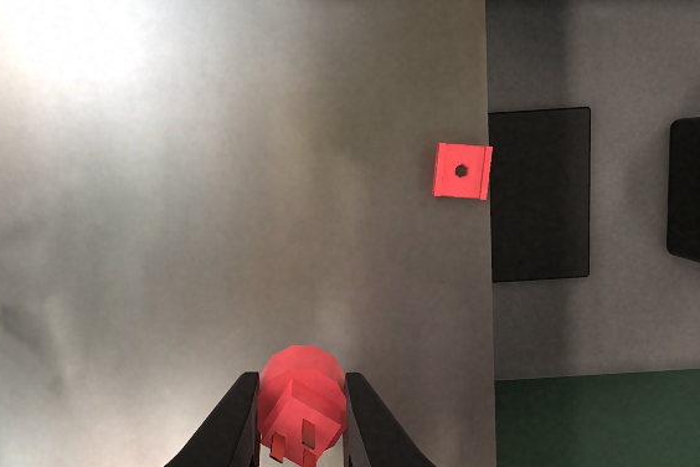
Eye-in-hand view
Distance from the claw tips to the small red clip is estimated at 7.8 centimetres.
